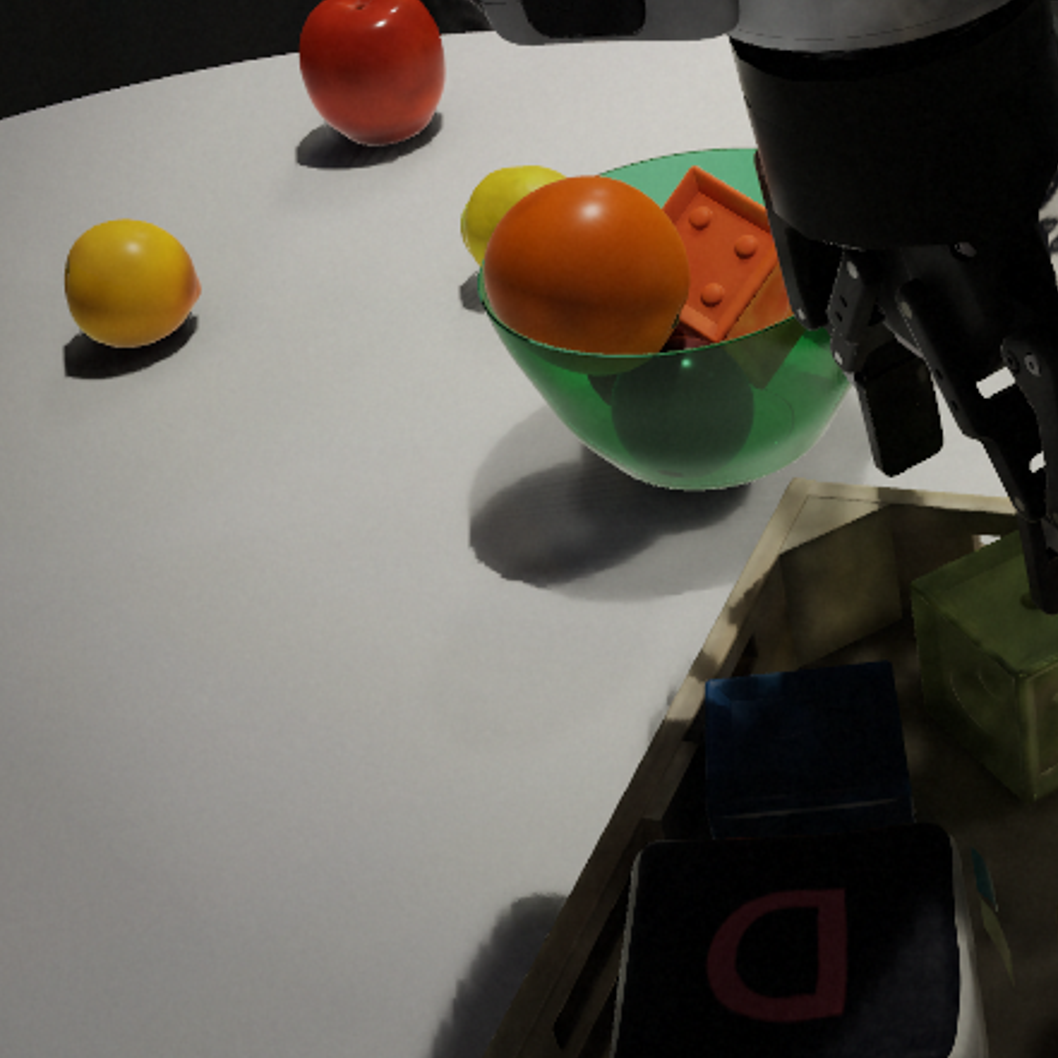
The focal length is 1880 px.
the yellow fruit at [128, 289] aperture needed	58 mm
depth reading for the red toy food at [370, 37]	962 mm
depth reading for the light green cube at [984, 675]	549 mm
